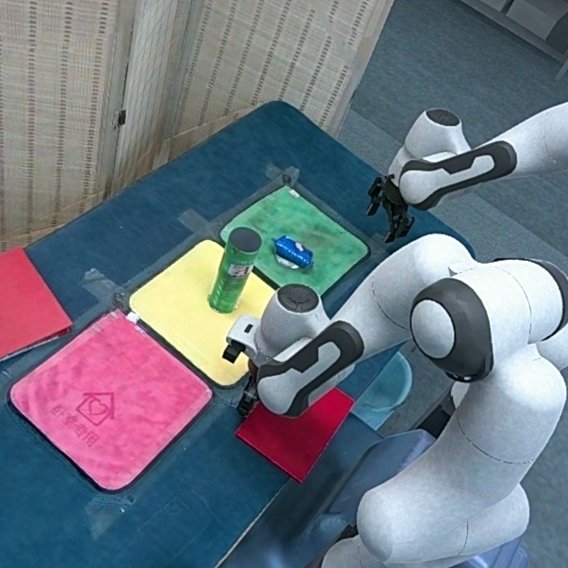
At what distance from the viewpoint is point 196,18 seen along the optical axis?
1968 millimetres

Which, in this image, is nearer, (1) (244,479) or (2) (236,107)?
(1) (244,479)

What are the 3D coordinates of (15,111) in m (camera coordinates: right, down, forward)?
(-0.597, -0.383, 1.569)

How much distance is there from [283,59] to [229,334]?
38.96 inches

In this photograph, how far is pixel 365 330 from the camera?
0.972 metres

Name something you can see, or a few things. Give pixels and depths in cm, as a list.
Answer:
- mat (73,387): 131.7 cm
- green towel (300,220): 174.3 cm
- blue packet (295,255): 161.2 cm
- green chip can (247,238): 141.5 cm

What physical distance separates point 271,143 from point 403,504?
3.894 feet

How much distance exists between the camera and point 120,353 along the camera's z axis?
1.387 meters

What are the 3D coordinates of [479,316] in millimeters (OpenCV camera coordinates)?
(213, 35, 773)

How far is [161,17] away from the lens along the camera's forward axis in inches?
70.17

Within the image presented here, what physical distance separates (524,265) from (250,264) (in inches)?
25.33

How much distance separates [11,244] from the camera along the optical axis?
75.45 inches

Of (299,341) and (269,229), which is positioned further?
(269,229)

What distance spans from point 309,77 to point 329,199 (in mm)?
376

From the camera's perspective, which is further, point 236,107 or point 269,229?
point 236,107

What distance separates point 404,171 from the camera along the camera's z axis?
4.446ft

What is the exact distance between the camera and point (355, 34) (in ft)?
5.929

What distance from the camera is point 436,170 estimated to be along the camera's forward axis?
1.304 m
